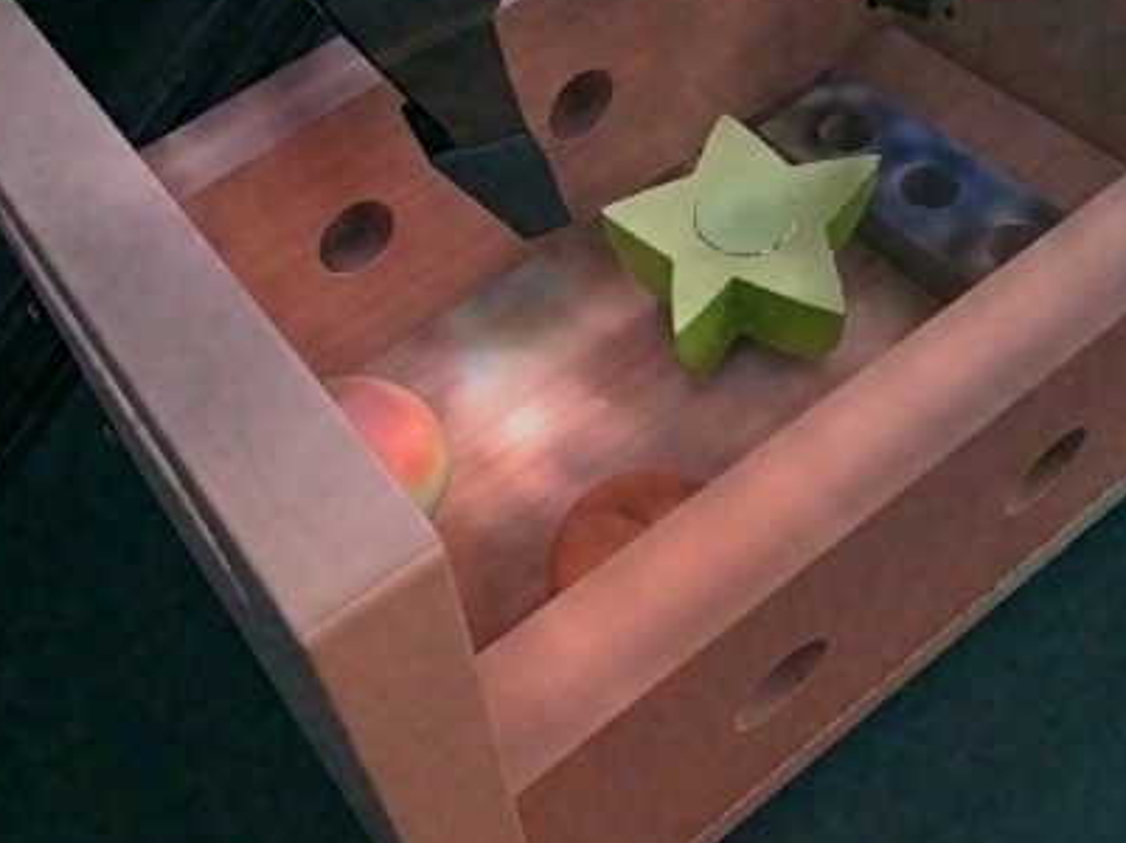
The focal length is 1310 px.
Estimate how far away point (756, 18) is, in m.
0.266
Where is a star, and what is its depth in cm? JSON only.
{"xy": [765, 223], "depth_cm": 22.8}
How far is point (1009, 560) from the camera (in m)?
0.206
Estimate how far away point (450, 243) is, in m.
0.251
